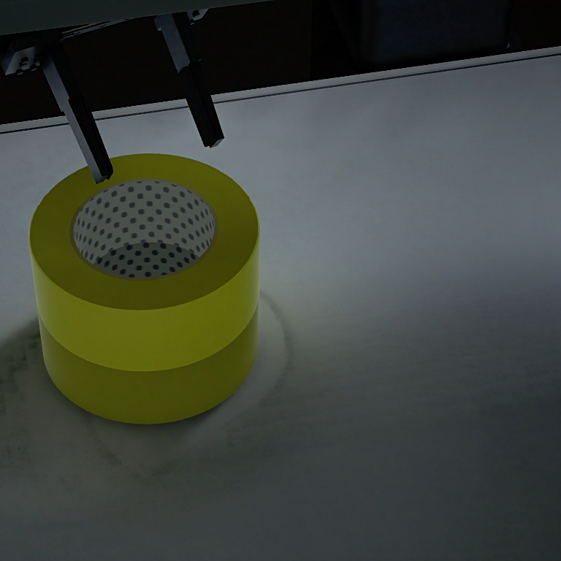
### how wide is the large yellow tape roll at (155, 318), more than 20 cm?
No

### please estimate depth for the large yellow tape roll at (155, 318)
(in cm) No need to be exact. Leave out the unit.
86

